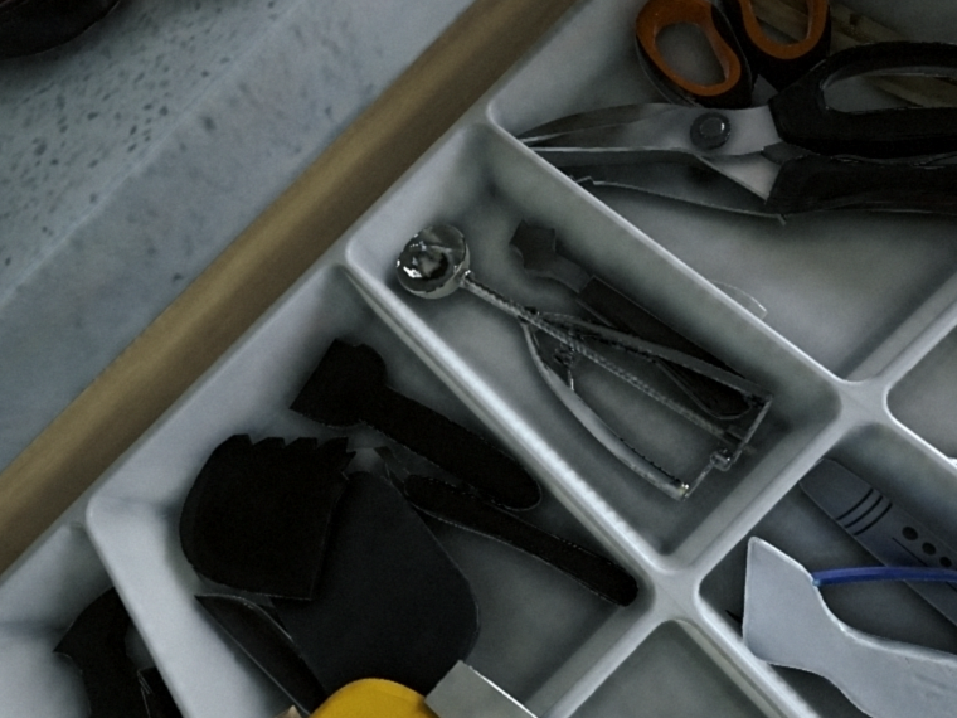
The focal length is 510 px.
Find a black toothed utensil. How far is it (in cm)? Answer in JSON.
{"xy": [294, 490], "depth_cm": 26.4}
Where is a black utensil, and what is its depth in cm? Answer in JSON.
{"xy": [341, 372], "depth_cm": 28.2}
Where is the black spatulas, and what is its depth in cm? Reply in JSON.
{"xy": [424, 619], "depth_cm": 20.9}
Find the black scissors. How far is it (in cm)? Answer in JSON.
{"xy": [824, 154], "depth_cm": 23.2}
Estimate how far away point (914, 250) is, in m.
0.23
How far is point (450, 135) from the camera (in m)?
0.26
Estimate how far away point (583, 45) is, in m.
0.27
